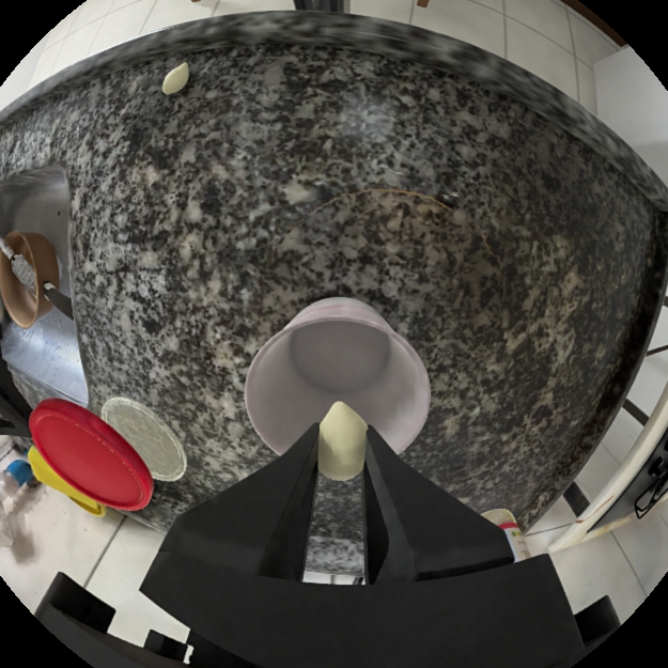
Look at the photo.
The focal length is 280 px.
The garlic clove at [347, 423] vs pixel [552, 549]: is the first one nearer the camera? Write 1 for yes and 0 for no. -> 1
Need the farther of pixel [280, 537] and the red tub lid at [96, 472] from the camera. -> the red tub lid at [96, 472]
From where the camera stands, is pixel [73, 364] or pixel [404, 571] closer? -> pixel [404, 571]
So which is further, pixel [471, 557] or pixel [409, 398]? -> pixel [409, 398]
